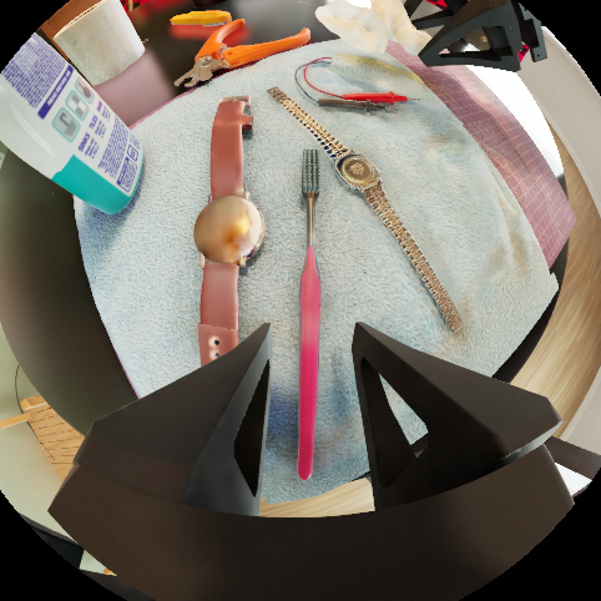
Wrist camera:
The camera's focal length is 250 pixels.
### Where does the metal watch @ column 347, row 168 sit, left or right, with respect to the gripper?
Right.

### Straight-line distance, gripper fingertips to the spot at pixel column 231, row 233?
Around 66 millimetres.

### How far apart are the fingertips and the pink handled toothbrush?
Around 30 millimetres.

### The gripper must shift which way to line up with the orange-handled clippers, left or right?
Left.

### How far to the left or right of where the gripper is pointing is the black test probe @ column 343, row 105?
Right by 27 millimetres.

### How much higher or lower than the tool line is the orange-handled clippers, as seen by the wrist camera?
Up by 174 millimetres.

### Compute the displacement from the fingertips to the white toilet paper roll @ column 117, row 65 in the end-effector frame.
Left by 219 millimetres / up by 227 millimetres / forward by 178 millimetres.

